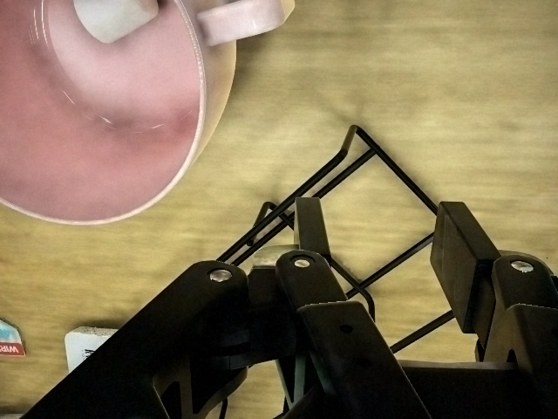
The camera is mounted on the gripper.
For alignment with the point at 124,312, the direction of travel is left.
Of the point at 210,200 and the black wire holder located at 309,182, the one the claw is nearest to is the black wire holder located at 309,182.
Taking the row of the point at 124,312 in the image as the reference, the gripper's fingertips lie above it.
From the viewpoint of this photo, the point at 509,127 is 27.6 cm away.
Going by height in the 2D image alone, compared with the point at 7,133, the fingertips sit lower.
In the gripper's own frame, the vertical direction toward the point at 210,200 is down.
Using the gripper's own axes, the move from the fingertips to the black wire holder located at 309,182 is 1.7 cm left, 1.7 cm down and 7.9 cm forward.
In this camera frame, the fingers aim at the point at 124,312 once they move down.
